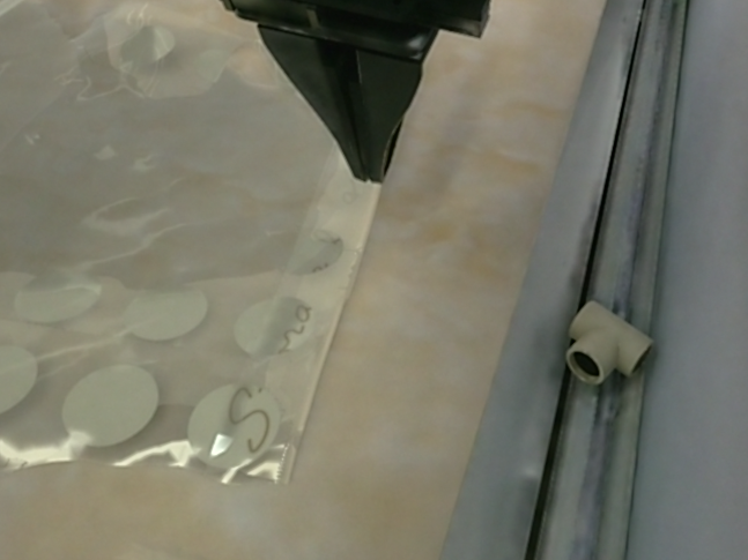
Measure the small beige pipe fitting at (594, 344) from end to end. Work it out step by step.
Real size ≈ 3.5 cm
Edge pixels: (570, 328), (635, 372)
Size in pixels = √((635 − 570)² + (372 − 328)²) = 78 px
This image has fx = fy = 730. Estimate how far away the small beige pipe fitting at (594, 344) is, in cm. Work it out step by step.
Depth = focal length × real size / size in pixels = 730 × 3.5 / 78 = 32.8 cm
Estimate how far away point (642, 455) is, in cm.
29.4
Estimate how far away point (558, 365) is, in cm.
33.8
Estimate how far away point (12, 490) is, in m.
0.222
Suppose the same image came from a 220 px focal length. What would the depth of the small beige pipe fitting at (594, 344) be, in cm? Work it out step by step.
Depth = focal length × real size / size in pixels = 220 × 3.5 / 78 = 9.9 cm
